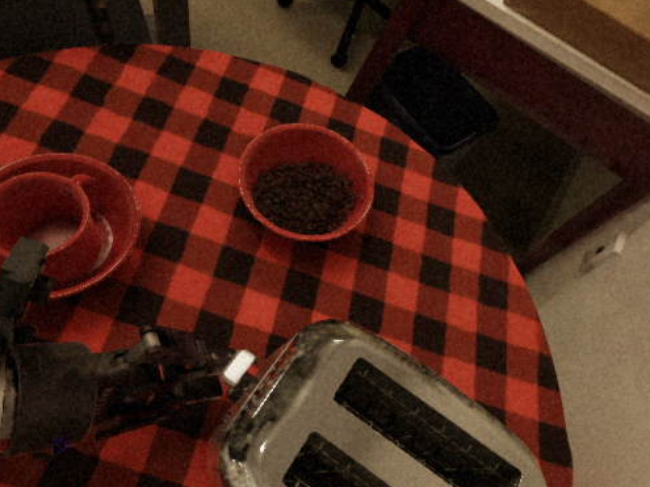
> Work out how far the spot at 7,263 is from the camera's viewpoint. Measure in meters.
0.331
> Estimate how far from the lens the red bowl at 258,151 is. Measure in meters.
0.562
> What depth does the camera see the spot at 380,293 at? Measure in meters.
0.558
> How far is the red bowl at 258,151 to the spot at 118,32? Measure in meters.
1.047
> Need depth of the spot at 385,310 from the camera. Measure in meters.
0.550
